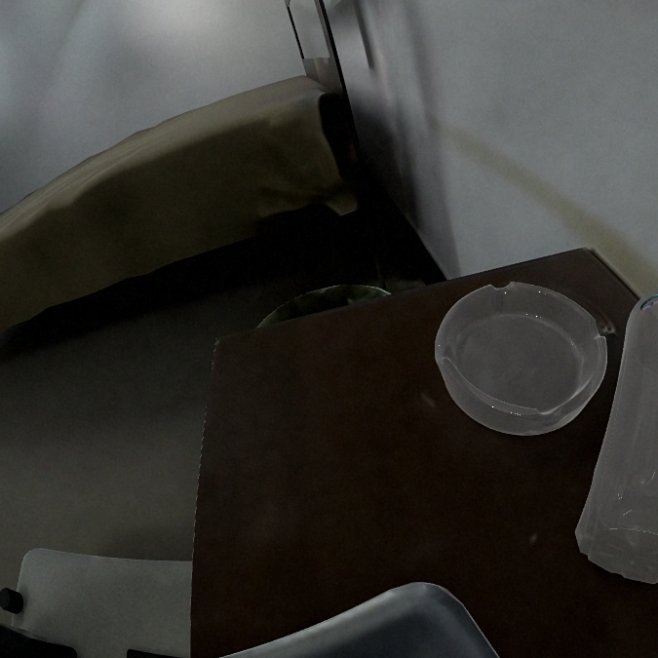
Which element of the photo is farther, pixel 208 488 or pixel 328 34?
pixel 328 34

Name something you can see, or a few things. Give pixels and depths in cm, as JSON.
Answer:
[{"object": "clear round dish", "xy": [492, 374], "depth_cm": 19.0}]

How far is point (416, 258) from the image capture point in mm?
969

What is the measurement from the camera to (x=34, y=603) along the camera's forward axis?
0.322m

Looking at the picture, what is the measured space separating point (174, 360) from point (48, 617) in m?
0.734

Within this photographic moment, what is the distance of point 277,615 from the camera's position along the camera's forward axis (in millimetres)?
129

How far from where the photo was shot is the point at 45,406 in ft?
3.079

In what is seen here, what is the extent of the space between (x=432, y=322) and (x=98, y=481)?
847mm

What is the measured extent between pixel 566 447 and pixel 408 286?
0.833m

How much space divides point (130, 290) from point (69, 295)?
0.624 meters

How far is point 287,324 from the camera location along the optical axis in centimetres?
27.0

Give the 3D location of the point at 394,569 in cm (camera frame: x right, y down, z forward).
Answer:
(2.9, 10.4, 13.6)

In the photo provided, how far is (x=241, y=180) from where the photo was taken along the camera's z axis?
0.654 meters

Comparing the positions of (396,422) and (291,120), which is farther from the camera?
(291,120)

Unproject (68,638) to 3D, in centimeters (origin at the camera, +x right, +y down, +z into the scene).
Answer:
(-34.7, 42.8, 28.8)

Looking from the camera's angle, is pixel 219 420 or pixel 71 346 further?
pixel 71 346

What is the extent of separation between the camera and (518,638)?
99 millimetres

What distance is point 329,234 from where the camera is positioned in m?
1.259
